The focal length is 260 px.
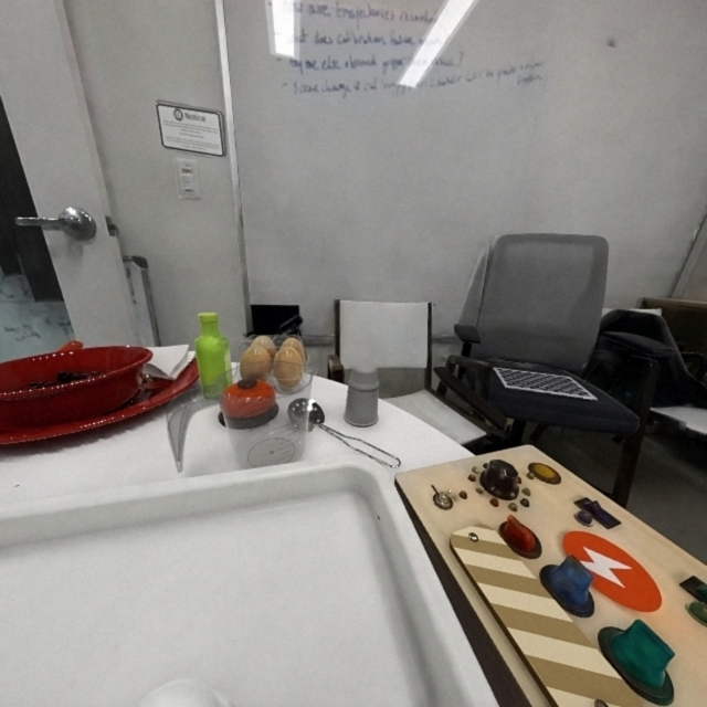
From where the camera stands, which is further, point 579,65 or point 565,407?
point 579,65

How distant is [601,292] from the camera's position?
3.549 feet

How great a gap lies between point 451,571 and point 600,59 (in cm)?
189.9

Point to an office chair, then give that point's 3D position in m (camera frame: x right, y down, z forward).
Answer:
(540, 273), at (0.855, -0.366, 1.176)

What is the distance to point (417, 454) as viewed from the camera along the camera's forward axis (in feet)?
0.891

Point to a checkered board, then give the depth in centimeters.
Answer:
[513,377], 106.9 centimeters

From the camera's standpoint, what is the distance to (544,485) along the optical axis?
0.667 feet

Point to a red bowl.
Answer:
[127,365]

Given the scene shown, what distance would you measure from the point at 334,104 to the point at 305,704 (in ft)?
4.382

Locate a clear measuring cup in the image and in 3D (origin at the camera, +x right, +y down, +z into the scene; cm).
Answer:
(271,405), at (-6.4, 4.1, 20.1)

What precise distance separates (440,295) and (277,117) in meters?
0.953

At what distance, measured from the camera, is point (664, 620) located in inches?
4.97

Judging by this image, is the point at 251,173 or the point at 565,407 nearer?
the point at 565,407

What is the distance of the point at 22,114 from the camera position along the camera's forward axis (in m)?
0.694

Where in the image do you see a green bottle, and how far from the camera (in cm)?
(210, 362), 33.5 cm

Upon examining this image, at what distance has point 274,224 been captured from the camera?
3.334ft

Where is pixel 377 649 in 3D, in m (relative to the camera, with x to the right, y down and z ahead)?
(0.012, 0.148, 0.129)

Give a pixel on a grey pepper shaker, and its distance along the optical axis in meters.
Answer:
(365, 403), 0.304 meters

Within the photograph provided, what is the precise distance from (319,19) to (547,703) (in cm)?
146.1

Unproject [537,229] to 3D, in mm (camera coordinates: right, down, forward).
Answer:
(899, -607, 1259)

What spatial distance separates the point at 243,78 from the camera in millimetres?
859

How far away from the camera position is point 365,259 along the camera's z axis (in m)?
1.132

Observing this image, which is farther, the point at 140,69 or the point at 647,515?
the point at 647,515
